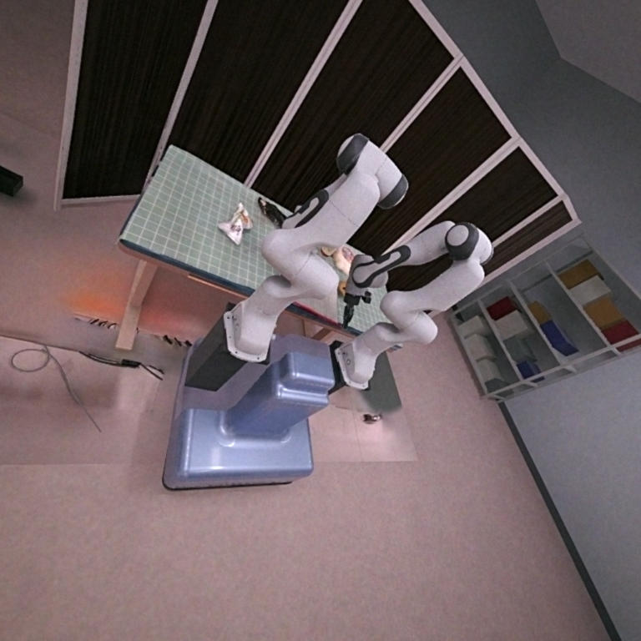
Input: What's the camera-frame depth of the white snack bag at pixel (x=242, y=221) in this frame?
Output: I'd say 131cm.
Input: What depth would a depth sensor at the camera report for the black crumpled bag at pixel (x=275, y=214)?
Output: The black crumpled bag at pixel (x=275, y=214) sits about 158cm away.
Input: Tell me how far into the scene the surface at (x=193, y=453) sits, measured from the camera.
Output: About 118cm from the camera.
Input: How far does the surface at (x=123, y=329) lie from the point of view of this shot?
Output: Estimated at 152cm.
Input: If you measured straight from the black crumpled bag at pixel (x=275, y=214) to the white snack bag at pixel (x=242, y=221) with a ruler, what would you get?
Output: That's roughly 31cm.
